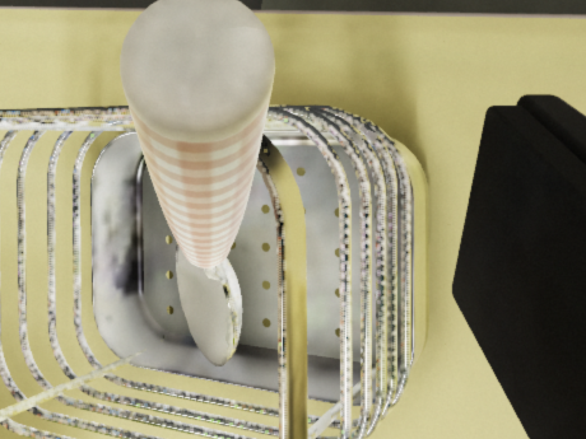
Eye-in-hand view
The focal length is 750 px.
Operator here: in the gripper camera, should I jog up or down to aim at the silver wire utensil holder at (393, 318)?
Answer:
down
closest to fingertips? point (161, 423) / point (96, 228)
Answer:
point (161, 423)
Horizontal alignment with the silver wire utensil holder at (393, 318) requires moving which way, left or right?
Answer:
right
how far forward must the claw go to be level with the silver wire utensil holder at (393, 318)
Answer:
around 65 mm
